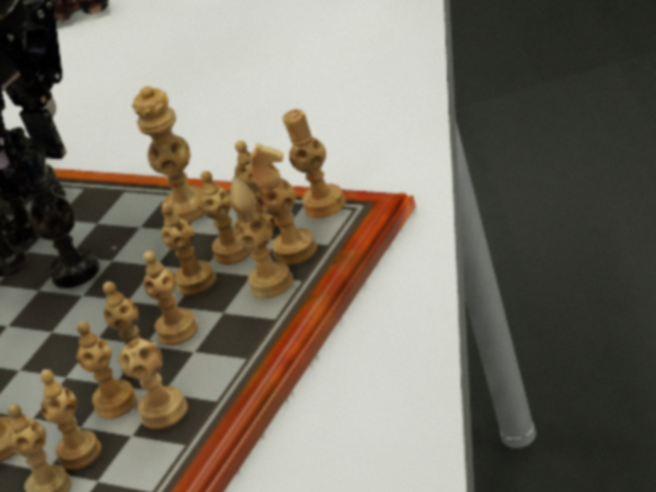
- depth from camera for the tan pawn at (23, 439)
Give it in m. Digits only.
= 0.954
- Check whether pixel (594, 62) lies at a greater depth than pixel (293, 411). True or false?
= True
- Identify whichever of pixel (544, 324) and pixel (294, 227) lies farther from the camera.
= pixel (544, 324)
- What is the distance between the camera and pixel (276, 230) (m)? Digits only.
= 1.142
- Estimate the distance between the camera and pixel (290, 124). Give it in m. Digits only.
= 1.102
- What depth would a depth sensor at the camera report for pixel (632, 371) (m)? Digits only.
= 2.063
